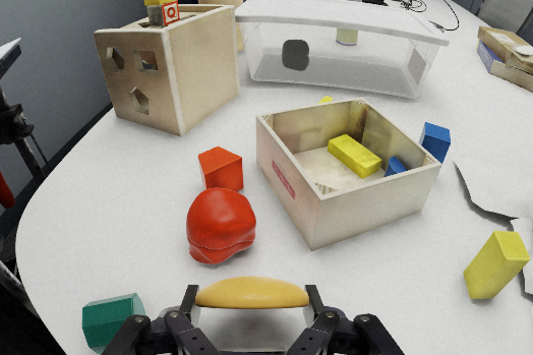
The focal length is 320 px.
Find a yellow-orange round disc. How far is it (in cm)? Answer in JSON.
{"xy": [265, 291], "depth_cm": 16.9}
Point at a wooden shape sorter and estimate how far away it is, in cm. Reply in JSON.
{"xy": [174, 97], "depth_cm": 35.6}
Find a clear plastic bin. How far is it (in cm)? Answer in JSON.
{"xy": [348, 61], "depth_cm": 43.5}
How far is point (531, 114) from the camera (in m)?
0.463
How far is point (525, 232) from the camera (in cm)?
25.8
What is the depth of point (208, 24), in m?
0.345
